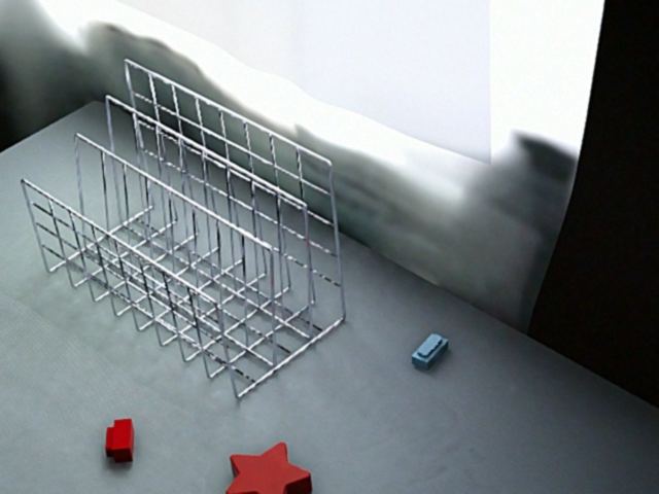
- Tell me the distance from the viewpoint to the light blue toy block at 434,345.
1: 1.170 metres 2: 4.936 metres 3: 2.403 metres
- 1
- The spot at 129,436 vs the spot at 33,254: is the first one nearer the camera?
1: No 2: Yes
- 2
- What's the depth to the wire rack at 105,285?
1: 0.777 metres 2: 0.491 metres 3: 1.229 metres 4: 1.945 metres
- 3
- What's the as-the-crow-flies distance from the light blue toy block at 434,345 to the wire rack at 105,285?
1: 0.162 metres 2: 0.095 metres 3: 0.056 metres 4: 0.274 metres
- 4
